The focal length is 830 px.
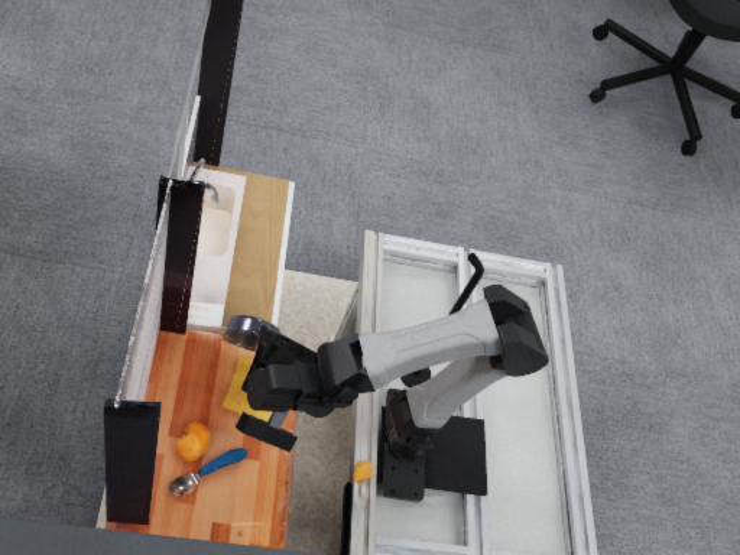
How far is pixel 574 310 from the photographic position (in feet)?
7.91

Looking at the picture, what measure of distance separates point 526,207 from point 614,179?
38.2 cm

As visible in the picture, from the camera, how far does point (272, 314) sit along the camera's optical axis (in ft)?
5.33

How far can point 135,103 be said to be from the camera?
243.5 centimetres

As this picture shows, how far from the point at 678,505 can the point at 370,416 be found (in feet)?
3.55

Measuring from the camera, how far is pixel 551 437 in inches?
62.19

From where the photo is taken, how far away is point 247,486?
1342mm

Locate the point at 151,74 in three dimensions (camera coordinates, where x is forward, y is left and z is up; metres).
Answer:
(2.514, 0.660, 0.612)

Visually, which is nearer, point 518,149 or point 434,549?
point 434,549

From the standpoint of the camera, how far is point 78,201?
2198 millimetres

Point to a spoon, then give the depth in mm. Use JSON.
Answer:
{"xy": [179, 487], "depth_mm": 1311}

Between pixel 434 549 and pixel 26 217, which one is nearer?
pixel 434 549

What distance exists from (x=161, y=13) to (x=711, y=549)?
7.335 feet

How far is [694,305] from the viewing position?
2.54 metres

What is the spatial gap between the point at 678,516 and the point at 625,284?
2.331 ft

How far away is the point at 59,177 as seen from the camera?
222.7 centimetres

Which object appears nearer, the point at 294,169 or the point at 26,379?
the point at 26,379

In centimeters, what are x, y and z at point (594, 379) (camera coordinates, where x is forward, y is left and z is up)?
(229.1, -61.8, -28.0)
